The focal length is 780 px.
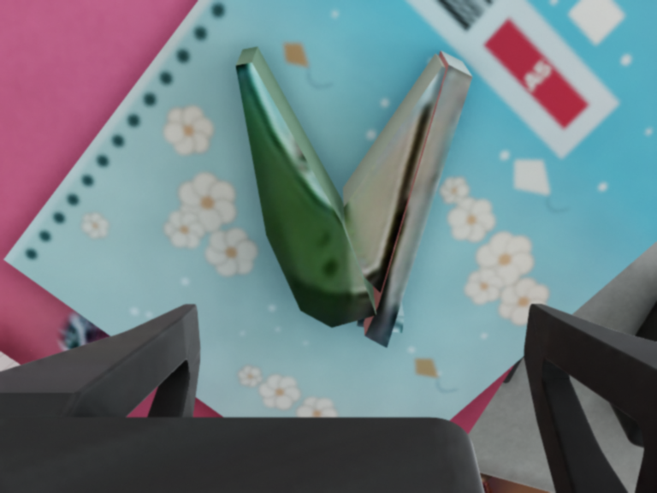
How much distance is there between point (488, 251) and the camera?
0.248m

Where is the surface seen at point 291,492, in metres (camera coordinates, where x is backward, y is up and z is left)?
(-0.089, -0.028, 0.004)

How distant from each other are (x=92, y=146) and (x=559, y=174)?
140mm

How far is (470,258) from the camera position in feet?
0.818

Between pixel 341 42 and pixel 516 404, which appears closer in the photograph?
pixel 341 42

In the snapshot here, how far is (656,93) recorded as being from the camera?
0.739 feet

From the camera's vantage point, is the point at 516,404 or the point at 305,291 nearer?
the point at 305,291

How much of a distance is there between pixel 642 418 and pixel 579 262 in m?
0.136

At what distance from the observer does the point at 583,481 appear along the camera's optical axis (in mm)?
151

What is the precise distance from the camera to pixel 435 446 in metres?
0.093

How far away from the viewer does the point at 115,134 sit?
9.08 inches

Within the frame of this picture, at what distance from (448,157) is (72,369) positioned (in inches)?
5.77

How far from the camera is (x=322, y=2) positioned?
21.4 centimetres

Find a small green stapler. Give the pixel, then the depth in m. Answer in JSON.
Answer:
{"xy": [316, 243], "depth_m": 0.225}

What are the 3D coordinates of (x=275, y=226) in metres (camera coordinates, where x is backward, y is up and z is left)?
(-0.223, 0.006, 0.015)

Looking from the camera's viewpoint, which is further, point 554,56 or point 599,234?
point 599,234

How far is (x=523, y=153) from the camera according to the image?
23.3 cm

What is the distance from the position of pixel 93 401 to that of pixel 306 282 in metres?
0.126
